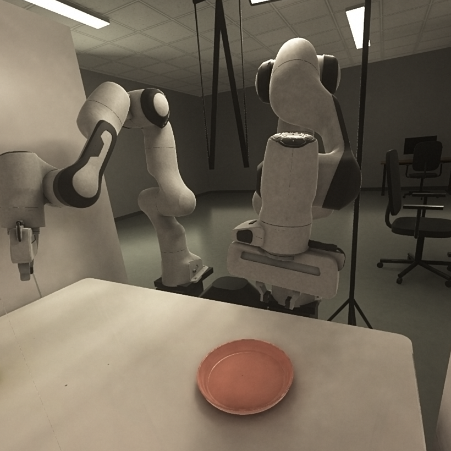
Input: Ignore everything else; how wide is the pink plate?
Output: 19.2 centimeters
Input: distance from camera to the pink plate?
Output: 54.5 centimeters
